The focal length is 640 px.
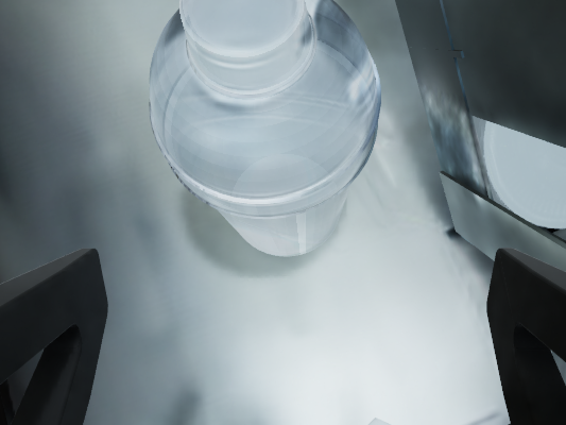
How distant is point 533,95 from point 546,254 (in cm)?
6.7

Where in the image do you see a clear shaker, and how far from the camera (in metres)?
(288,147), 0.222 metres

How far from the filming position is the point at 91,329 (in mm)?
112

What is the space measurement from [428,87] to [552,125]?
0.106 m

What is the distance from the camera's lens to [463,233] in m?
0.347

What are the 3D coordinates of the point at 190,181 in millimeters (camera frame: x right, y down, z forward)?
(-35, -12, 248)

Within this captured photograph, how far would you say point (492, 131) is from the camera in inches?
11.52

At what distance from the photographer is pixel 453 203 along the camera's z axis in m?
0.343

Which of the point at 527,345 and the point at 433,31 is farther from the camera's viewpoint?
the point at 433,31

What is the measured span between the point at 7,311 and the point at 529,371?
0.078m

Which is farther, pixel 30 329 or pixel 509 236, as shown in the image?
pixel 509 236

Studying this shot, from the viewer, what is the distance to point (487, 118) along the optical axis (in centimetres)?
27.3

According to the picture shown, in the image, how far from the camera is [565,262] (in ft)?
0.793

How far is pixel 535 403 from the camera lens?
99 millimetres

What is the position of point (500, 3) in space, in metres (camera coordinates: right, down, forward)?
(0.078, -0.074, 0.227)

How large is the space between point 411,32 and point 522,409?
0.248 m

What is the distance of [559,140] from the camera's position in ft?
0.735

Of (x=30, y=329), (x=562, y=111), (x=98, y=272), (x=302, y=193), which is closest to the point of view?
(x=30, y=329)
